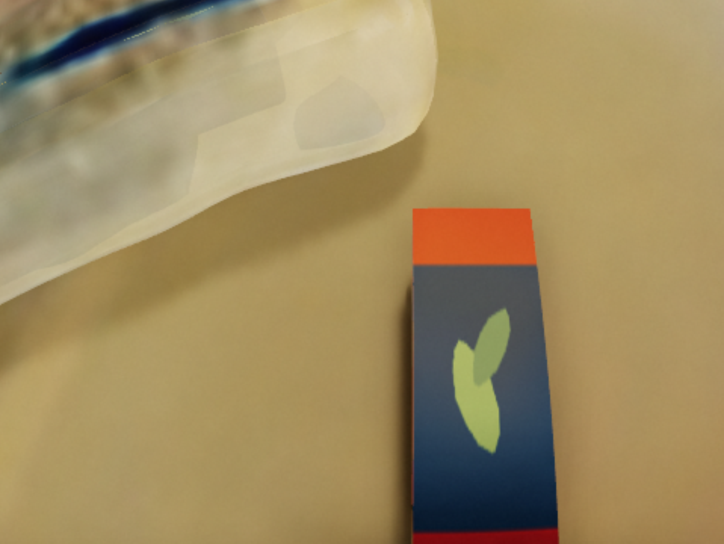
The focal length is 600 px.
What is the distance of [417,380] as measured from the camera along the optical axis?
0.274 feet

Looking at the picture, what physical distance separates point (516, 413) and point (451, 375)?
0.011 metres

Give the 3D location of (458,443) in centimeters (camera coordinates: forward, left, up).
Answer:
(7.9, -1.3, -2.3)

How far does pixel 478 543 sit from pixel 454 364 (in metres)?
0.025

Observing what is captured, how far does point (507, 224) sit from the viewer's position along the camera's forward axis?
0.095 m

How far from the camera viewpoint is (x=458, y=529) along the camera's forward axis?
0.239ft

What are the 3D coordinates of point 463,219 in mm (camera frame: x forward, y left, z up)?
(96, -16, 8)

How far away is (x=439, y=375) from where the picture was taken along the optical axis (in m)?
0.083

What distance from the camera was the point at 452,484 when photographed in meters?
0.076

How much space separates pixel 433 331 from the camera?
0.087 metres

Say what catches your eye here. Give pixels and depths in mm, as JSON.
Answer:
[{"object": "red toothpaste box", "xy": [473, 302], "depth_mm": 88}]

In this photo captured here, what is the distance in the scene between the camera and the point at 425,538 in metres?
0.073

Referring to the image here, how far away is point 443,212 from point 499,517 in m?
0.049

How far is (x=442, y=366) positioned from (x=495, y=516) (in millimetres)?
23

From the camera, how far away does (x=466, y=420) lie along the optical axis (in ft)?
0.262
